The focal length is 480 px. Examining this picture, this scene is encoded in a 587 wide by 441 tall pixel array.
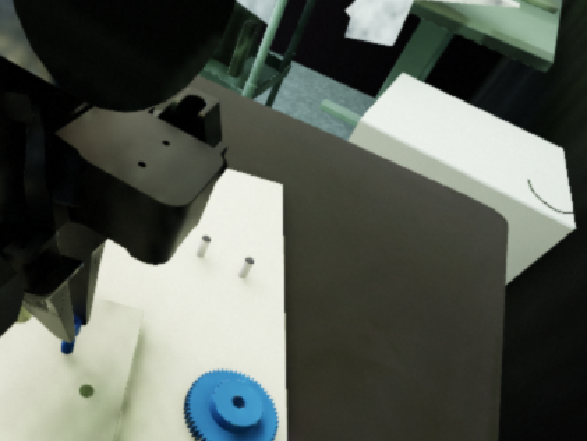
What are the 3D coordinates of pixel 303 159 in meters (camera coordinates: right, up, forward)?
(0.001, 0.063, 0.615)

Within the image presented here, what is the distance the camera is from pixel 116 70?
0.110 metres

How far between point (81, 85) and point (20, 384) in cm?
21.1

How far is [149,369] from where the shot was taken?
299 mm

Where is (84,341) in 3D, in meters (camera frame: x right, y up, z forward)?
(-0.134, -0.077, 0.277)

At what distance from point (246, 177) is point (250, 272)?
0.464 ft

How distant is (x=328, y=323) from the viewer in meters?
0.418

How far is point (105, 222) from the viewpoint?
0.575 feet

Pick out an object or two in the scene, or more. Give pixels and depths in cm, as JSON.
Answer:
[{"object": "blue round toothed disc", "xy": [226, 426], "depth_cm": 27.6}]

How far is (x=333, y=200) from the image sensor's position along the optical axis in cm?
57.2

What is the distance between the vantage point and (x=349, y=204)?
0.577 meters

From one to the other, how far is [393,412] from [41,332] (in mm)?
265

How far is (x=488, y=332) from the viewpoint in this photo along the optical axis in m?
0.496

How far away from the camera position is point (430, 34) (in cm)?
160.8

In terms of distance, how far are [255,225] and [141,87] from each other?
35.6cm
